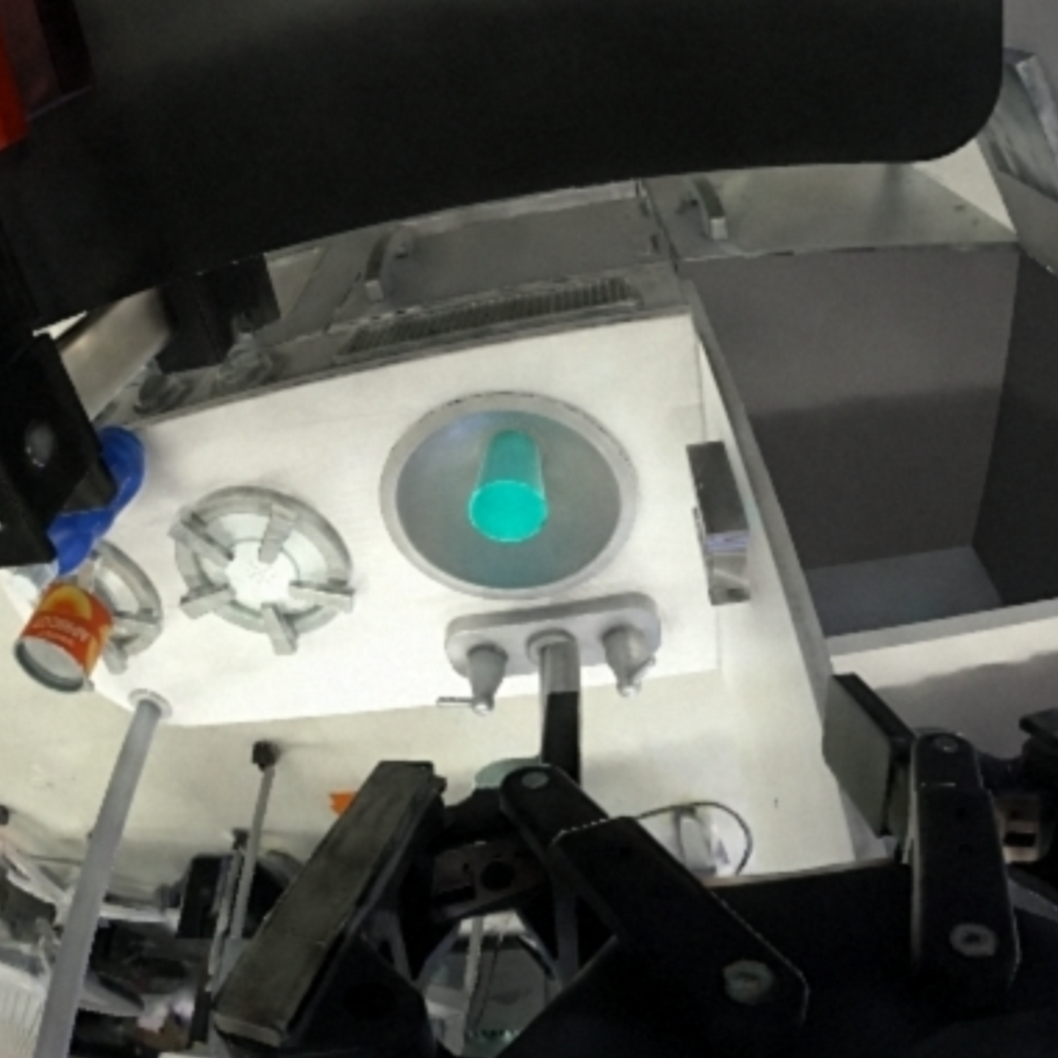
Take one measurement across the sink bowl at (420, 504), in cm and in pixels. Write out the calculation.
Actual size ≈ 16.3 cm
Edges: (377, 495), (635, 495)
Apparent size = 635 - 377 = 258 px
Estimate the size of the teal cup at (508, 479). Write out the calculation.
Actual size ≈ 7.5 cm
Edges: (508, 430), (508, 540)
Apparent size = 540 - 430 = 110 px
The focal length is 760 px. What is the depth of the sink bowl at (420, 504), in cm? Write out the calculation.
Distance = focal length × actual size / apparent size = 760 × 16.3 / 258 = 48.0 cm
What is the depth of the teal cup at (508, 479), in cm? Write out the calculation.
Distance = focal length × actual size / apparent size = 760 × 7.5 / 110 = 51.8 cm
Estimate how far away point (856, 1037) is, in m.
0.064
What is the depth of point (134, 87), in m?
0.095
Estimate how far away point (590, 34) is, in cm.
9.7
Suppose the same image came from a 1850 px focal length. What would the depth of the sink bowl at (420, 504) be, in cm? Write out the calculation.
Distance = focal length × actual size / apparent size = 1850 × 16.3 / 258 = 116.9 cm
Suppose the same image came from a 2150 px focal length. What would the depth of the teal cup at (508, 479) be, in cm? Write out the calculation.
Distance = focal length × actual size / apparent size = 2150 × 7.5 / 110 = 146.6 cm
